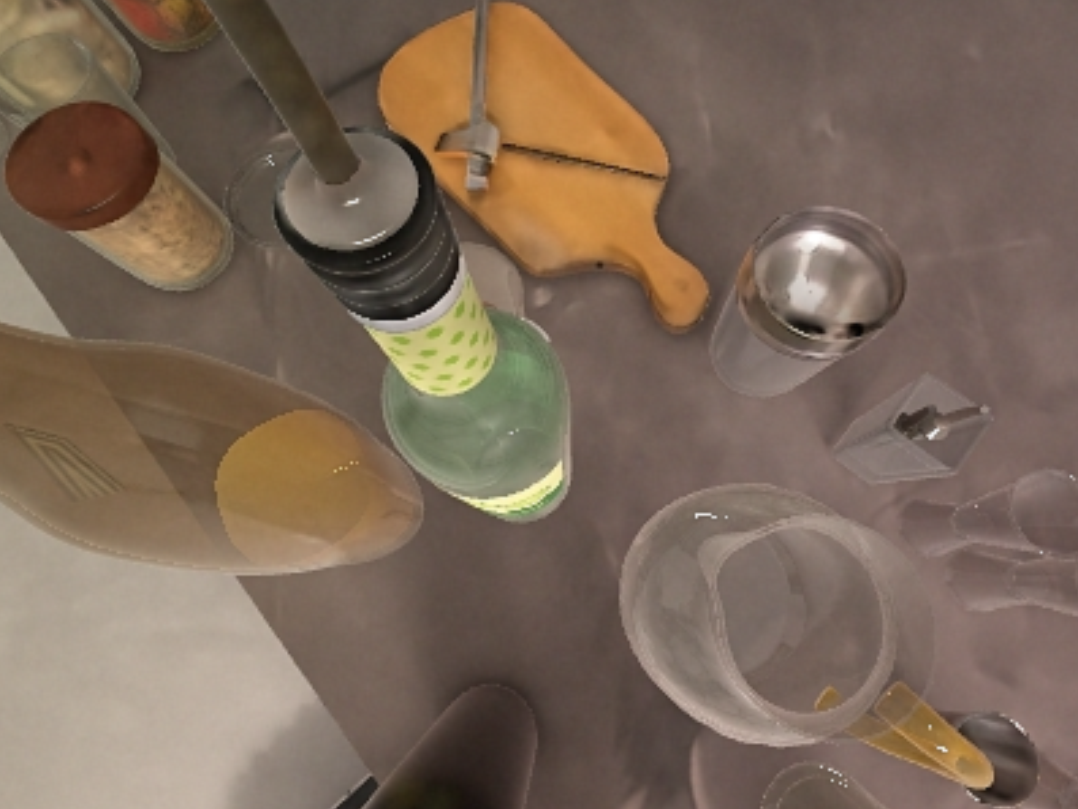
Q1. Measure the width of the glass jug @ 807,650 from the image. Answer in a sentence.
A1. I'd estimate 14.4 centimetres.

Q2. Kindly provide the distance between the clear jigger @ 1060,511 and the glass jug @ 807,650. Tell me briefly.
A2. 15.8 centimetres

Q3. Compare the depth of the light green bottle @ 500,378 and the glass jug @ 807,650; which is closer to the camera? Answer in a sentence.
A3. The light green bottle is closer.

Q4. How far is it from the light green bottle @ 500,378 over to the wooden cutting board @ 615,207? Tell me briefly.
A4. Looks like 31.7 centimetres.

